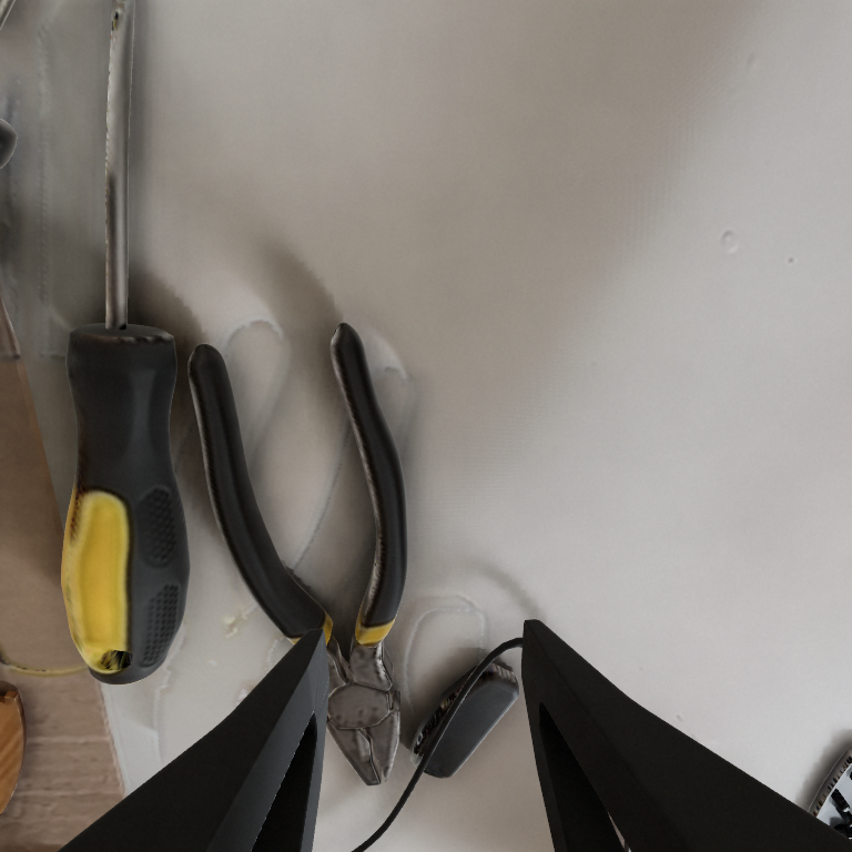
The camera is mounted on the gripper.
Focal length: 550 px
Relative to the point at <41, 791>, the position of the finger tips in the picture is higher.
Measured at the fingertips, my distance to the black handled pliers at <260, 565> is 60 millimetres.
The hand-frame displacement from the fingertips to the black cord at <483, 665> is 19 millimetres right, 44 millimetres down and 40 millimetres forward.
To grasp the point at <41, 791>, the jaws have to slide left.
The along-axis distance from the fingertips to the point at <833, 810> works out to 56 millimetres.
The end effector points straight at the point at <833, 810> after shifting 163 millimetres right and 139 millimetres down.
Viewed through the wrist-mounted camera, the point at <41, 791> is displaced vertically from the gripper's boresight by 107 millimetres down.
